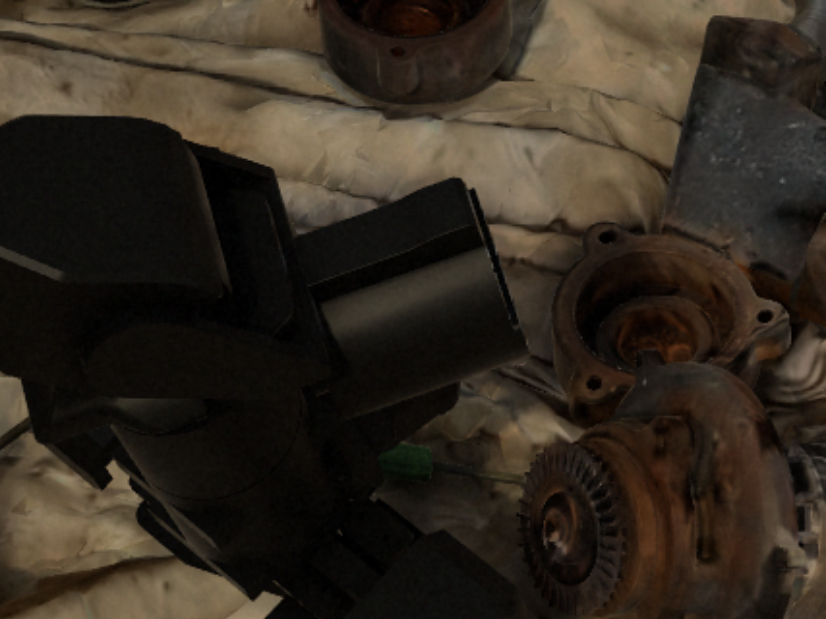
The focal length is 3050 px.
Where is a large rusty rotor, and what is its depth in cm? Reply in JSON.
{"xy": [699, 457], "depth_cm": 109.8}
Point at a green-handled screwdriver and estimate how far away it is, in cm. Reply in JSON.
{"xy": [395, 465], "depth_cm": 117.1}
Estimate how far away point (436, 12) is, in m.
1.283
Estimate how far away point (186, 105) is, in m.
1.259
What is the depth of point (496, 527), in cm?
117.6
